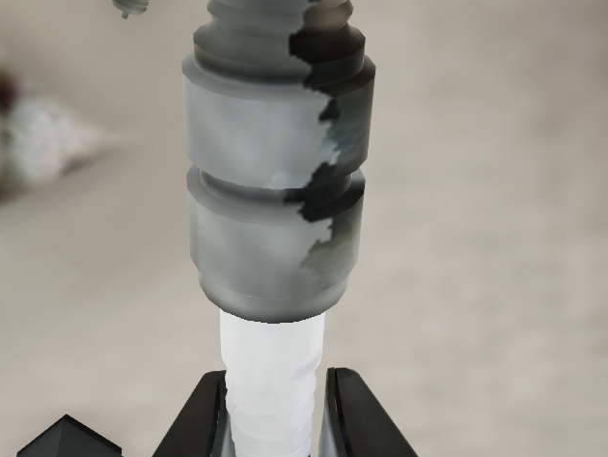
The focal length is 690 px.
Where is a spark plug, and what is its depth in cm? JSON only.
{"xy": [313, 108], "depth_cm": 5.8}
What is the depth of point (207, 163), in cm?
6.3
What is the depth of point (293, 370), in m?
0.075
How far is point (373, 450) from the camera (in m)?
0.073
